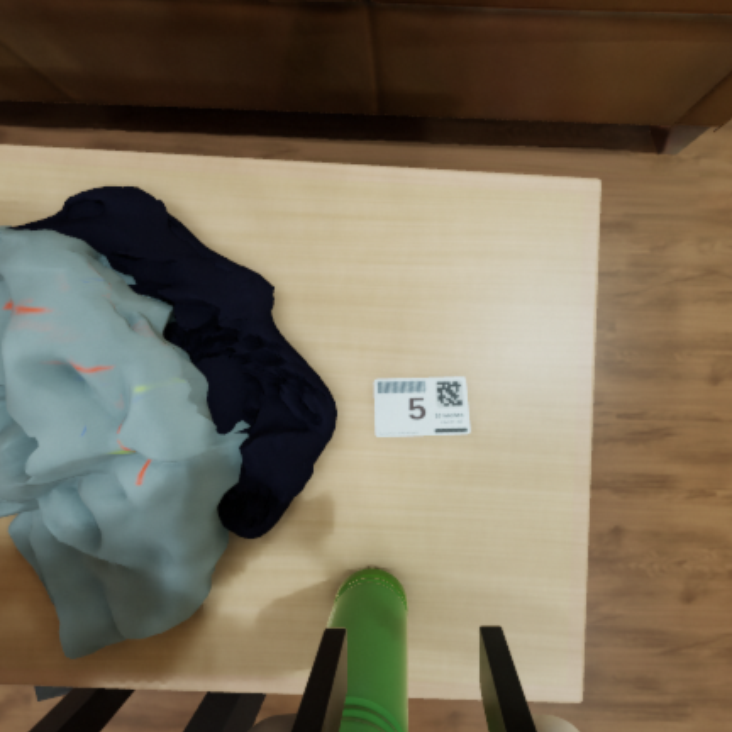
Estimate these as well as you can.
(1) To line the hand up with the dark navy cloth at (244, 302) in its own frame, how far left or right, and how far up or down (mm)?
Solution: Left by 143 mm, up by 149 mm
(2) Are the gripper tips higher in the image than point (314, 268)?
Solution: No
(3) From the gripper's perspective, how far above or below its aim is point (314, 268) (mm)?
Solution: Up by 186 mm
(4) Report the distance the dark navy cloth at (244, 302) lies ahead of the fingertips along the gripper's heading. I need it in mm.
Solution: Roughly 177 mm
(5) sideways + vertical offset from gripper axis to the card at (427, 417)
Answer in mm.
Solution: Right by 14 mm, up by 47 mm
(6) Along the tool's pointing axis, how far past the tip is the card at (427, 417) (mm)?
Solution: Roughly 202 mm
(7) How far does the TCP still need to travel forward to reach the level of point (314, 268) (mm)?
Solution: Roughly 205 mm
